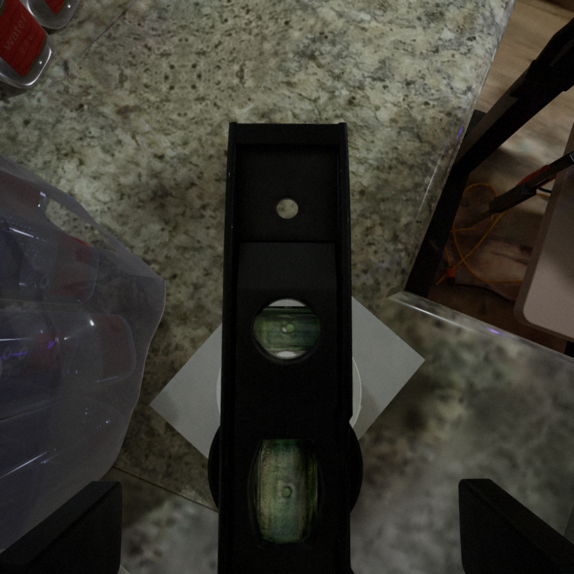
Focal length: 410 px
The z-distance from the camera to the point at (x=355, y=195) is 0.386 meters.
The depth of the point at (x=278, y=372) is 0.119 meters.
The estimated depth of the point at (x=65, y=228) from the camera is 0.383 meters.
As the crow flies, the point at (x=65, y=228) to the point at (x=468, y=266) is 1.151 meters.
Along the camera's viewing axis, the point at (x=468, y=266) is 1.242 meters out.
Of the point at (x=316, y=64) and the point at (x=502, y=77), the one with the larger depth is the point at (x=502, y=77).
